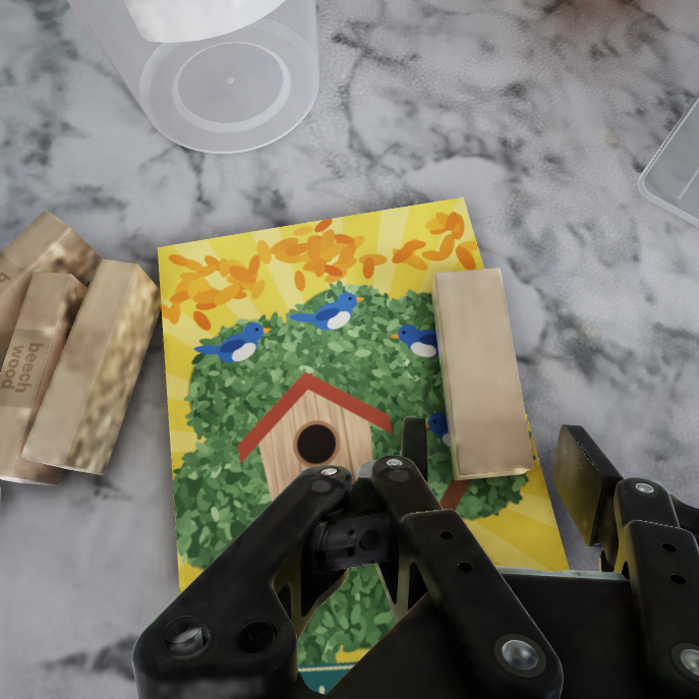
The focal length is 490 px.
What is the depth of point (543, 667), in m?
0.066
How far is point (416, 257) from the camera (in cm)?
20.1
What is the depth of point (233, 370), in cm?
18.6
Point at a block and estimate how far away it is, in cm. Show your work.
Location: (91, 390)
Opposite edges: (61, 467), (132, 263)
Size in pixels = sqrt((132 - 61)**2 + (467 - 263)**2) = 216 px
True size ~ 7.5 cm
Depth = focal length * true size / size in pixels = 490 * 7.5 / 216 = 17.0 cm
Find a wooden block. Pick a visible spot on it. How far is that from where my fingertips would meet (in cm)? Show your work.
Where the fingertips would meet: at (486, 443), depth ~ 16.9 cm
Wooden block: at (458, 295), depth ~ 17.8 cm
Ahead = object depth - fingertip depth = 17.8 - 16.9 = 0.9 cm
Right of the fingertips ~ -0.9 cm
Down from the fingertips ~ -5.2 cm
Total distance = sqrt(ahead**2 + right**2 + down**2) = sqrt(0.9**2 + (-0.9)**2 + (-5.2)**2) = 5.4 cm
